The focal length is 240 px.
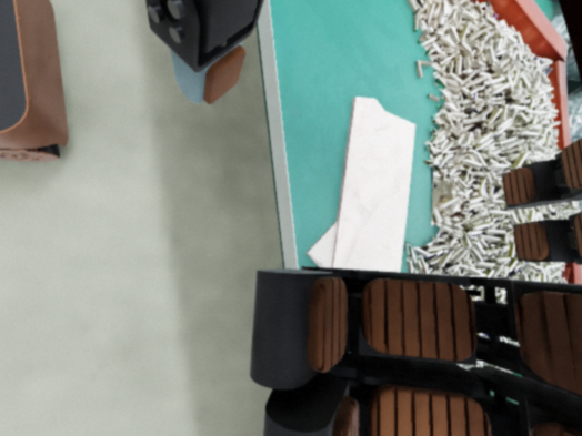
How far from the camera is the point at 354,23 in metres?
0.23

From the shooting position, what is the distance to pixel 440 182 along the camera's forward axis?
0.925 ft

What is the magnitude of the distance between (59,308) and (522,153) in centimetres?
107.9

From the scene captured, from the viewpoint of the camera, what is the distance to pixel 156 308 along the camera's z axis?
2.611ft

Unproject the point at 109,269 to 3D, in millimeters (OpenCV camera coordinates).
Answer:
(-585, 164, 729)

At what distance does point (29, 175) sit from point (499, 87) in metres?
1.03

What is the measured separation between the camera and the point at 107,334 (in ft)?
2.39

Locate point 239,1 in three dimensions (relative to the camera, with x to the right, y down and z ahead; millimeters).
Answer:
(-15, -59, 65)

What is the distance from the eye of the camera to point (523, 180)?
0.13 meters

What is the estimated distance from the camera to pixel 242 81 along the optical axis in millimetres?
927

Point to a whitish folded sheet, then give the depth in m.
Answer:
(383, 152), 0.244 m

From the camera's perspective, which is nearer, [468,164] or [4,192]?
[468,164]

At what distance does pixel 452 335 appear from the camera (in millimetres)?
61

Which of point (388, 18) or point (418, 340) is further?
point (388, 18)

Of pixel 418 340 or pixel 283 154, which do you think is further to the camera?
pixel 283 154

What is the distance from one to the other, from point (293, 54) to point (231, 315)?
3.022ft

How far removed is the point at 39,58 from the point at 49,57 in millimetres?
75

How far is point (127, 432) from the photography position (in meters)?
0.76
